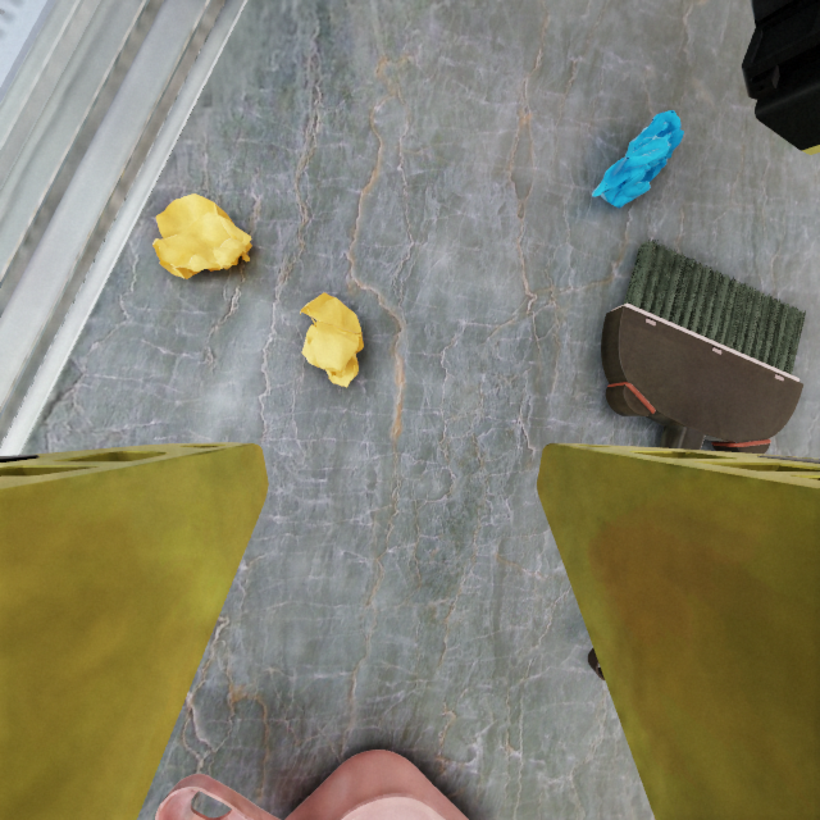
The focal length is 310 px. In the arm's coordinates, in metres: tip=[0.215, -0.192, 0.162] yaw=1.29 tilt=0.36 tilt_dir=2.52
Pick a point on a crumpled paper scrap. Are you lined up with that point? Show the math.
Crumpled paper scrap: at (344, 342)
Spot straight below the gripper: (385, 431)
Gap right in the image: about -0.024 m
Gap up in the image: about 0.052 m
Image right, in the arm's axes = (cos(yaw), sin(yaw)) = (cos(1.29), sin(1.29)) = (0.277, 0.961)
Image up, in the arm's axes = (-sin(yaw), cos(yaw)) = (-0.961, 0.277)
Move = gap right * image right + gap up * image up = -0.024 * (0.277, 0.961) + 0.052 * (-0.961, 0.277) = (-0.057, -0.009) m
New position = tip + move = (0.215, -0.192) + (-0.057, -0.009) = (0.158, -0.201) m
Distance to move = sqrt((-0.057)^2 + (-0.009)^2) = 0.058 m
Lined up (within 0.02 m)? 0.058 >= 0.02, so no
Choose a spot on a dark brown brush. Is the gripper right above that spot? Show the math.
Dark brown brush: at (732, 356)
Spot straight below the gripper: (385, 431)
Gap right in the image: about 0.241 m
Gap up in the image: about 0.052 m
Image right, in the arm's axes = (cos(yaw), sin(yaw)) = (cos(1.29), sin(1.29)) = (0.277, 0.961)
Image up, in the arm's axes = (-sin(yaw), cos(yaw)) = (-0.961, 0.277)
Move = gap right * image right + gap up * image up = 0.241 * (0.277, 0.961) + 0.052 * (-0.961, 0.277) = (0.017, 0.246) m
New position = tip + move = (0.215, -0.192) + (0.017, 0.246) = (0.232, 0.054) m
Distance to move = sqrt(0.017^2 + 0.246^2) = 0.247 m
Lined up (within 0.02 m)? 0.247 >= 0.02, so no
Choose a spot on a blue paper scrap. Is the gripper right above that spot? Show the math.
Blue paper scrap: at (665, 140)
Spot straight below the gripper: (385, 431)
Gap right in the image: about 0.169 m
Gap up in the image: about 0.180 m
Image right, in the arm's axes = (cos(yaw), sin(yaw)) = (cos(1.29), sin(1.29)) = (0.277, 0.961)
Image up, in the arm's axes = (-sin(yaw), cos(yaw)) = (-0.961, 0.277)
Move = gap right * image right + gap up * image up = 0.169 * (0.277, 0.961) + 0.180 * (-0.961, 0.277) = (-0.126, 0.212) m
New position = tip + move = (0.215, -0.192) + (-0.126, 0.212) = (0.089, 0.020) m
Distance to move = sqrt((-0.126)^2 + 0.212^2) = 0.247 m
Lined up (within 0.02 m)? 0.247 >= 0.02, so no
